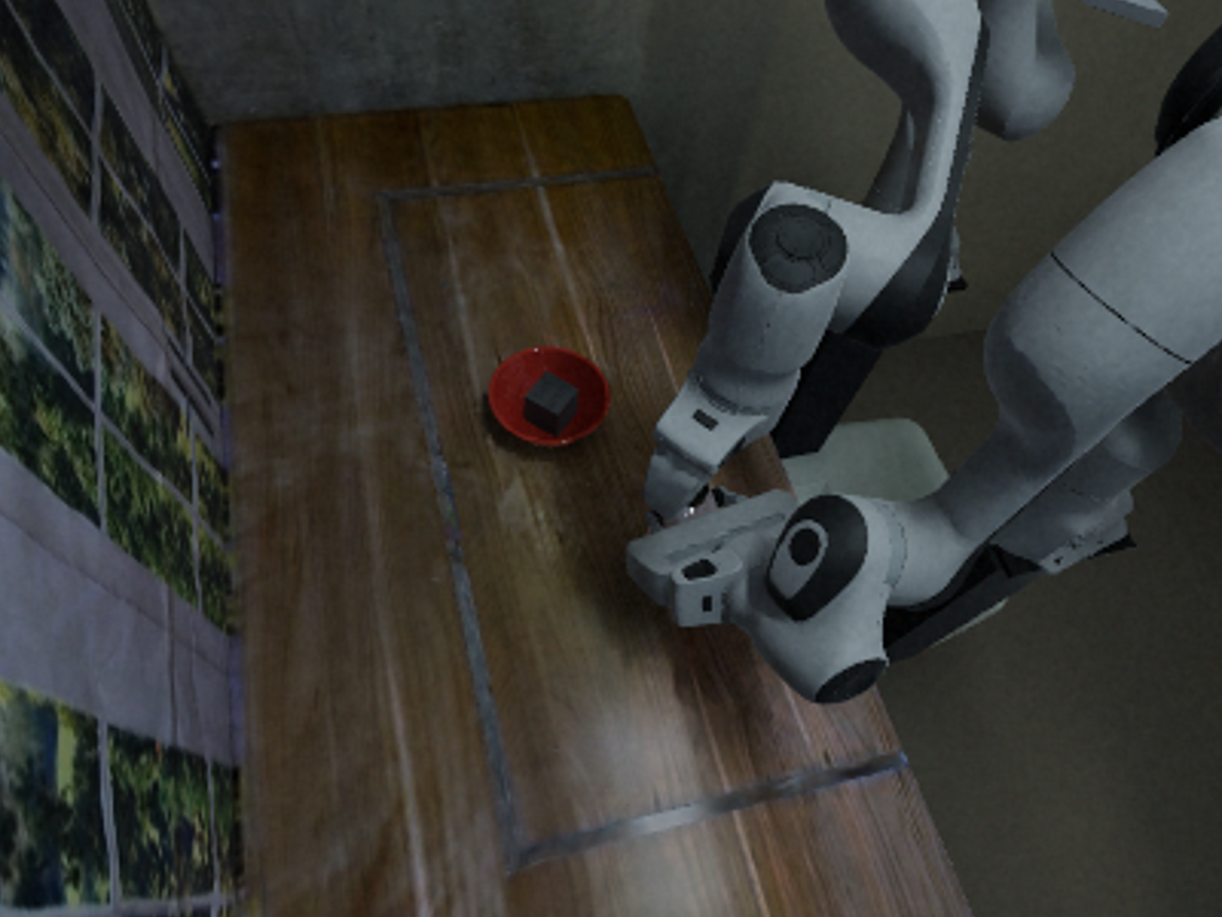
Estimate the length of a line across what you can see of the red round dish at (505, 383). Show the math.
True size ~ 16.5 cm
Opposite edges: (488, 395), (610, 395)
Size in the image = 610 - 488 = 122 px
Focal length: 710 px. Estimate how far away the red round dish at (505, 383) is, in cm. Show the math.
Distance from the camera = focal length * true size / size in the image = 710 * 16.5 / 122 = 96.0 cm
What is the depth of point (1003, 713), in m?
1.770
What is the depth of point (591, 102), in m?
1.335
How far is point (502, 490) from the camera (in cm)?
94.4
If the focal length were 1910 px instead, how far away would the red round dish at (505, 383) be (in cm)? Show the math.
Distance from the camera = focal length * true size / size in the image = 1910 * 16.5 / 122 = 258.3 cm
